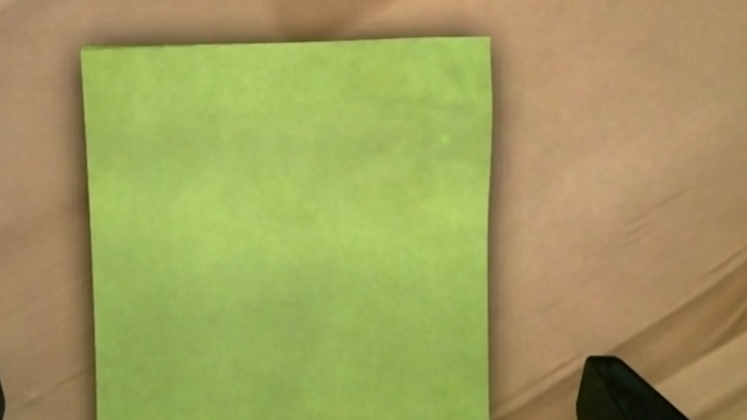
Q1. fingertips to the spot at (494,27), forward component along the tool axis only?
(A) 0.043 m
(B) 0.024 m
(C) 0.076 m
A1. C

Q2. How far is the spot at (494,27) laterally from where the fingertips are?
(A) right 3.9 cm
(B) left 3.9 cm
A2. A

